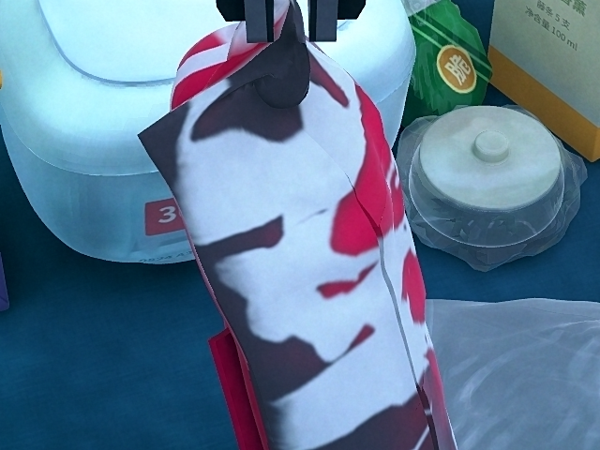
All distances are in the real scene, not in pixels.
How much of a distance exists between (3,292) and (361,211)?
0.300m

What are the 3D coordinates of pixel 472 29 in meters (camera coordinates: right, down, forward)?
(0.079, -0.089, 0.834)

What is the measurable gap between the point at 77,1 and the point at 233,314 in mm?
260

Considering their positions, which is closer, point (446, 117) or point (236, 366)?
point (236, 366)

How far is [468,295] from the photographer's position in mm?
771

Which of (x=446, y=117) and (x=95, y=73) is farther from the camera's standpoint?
(x=446, y=117)

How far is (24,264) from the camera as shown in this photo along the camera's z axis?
779mm

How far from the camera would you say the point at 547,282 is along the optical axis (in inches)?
30.58

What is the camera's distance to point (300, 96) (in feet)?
1.533

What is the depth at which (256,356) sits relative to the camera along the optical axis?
1.597 feet

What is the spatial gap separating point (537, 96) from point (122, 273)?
207 mm

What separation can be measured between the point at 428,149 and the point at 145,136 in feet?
1.134

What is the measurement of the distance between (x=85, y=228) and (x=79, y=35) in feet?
0.267

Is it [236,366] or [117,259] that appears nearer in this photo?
[236,366]

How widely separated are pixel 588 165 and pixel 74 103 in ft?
0.839

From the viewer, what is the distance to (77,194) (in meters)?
0.707

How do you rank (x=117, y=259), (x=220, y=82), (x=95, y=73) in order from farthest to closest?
(x=117, y=259) > (x=95, y=73) > (x=220, y=82)

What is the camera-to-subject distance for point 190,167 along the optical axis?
1.496 ft

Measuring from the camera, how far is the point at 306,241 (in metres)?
0.476

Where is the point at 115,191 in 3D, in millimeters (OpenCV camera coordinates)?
(-71, -13, 703)

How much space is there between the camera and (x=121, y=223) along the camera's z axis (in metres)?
0.724

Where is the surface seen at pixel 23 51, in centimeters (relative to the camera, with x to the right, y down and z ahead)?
(-10.7, -6.7, 70.4)

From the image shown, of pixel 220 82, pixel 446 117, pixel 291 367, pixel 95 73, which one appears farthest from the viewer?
pixel 446 117
